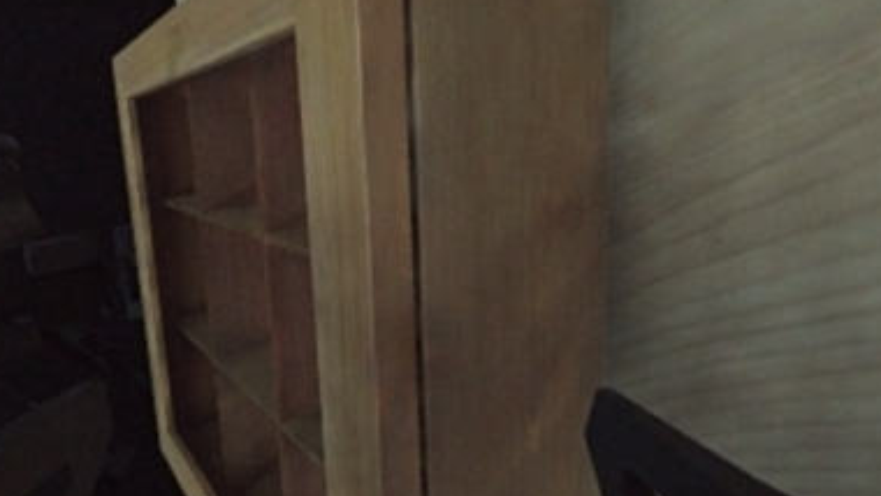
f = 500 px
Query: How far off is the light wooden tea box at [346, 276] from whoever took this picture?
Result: 10 cm.
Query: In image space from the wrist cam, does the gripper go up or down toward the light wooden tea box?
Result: Up.
